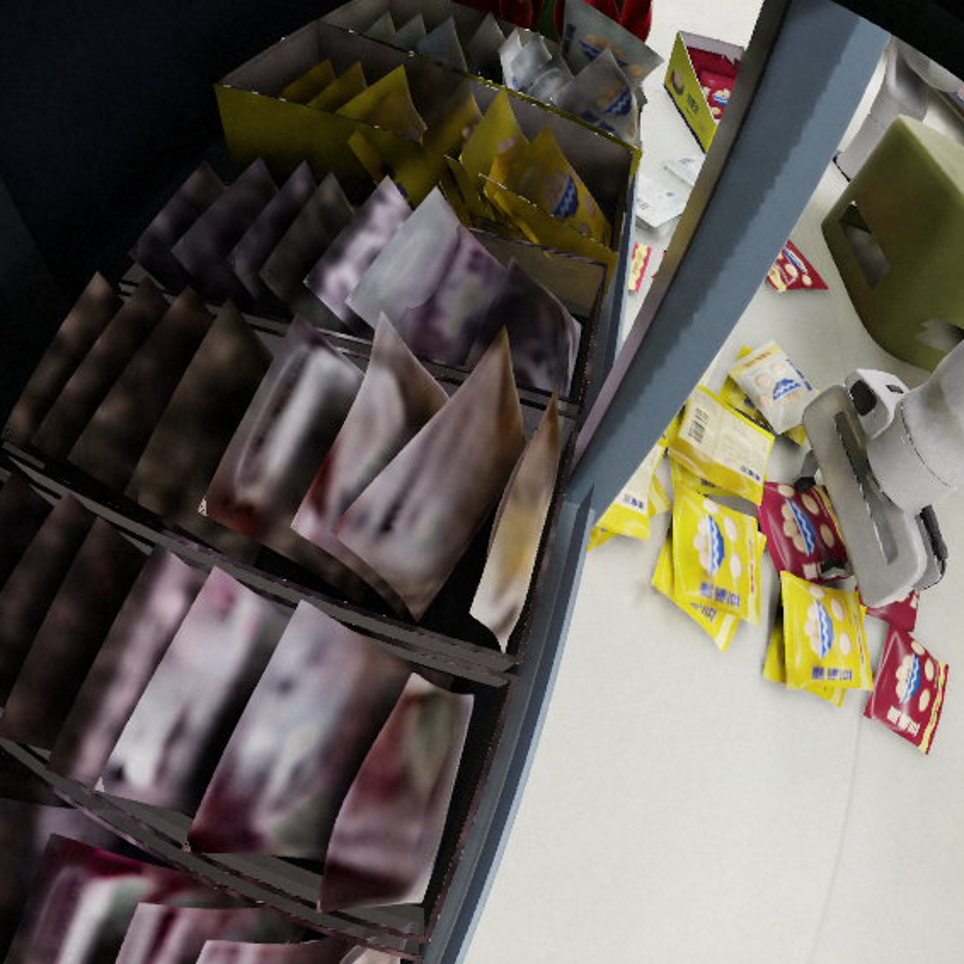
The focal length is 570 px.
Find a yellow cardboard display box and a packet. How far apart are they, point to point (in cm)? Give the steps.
Yellow cardboard display box: at (690, 103), depth ~ 88.6 cm
Packet: at (421, 259), depth ~ 32.6 cm
Difference in the image plane ~ 70.2 cm
Depth difference = 88.6 - 32.6 = 56.0 cm
Straight-line distance = sqrt(difference in the image plane**2 + depth difference**2) = sqrt(70.2**2 + 56.0**2) = 89.8 cm
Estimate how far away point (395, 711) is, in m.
0.19
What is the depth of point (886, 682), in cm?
38.2
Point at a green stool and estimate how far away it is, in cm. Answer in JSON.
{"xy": [941, 263], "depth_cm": 50.5}
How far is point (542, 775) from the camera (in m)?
0.37
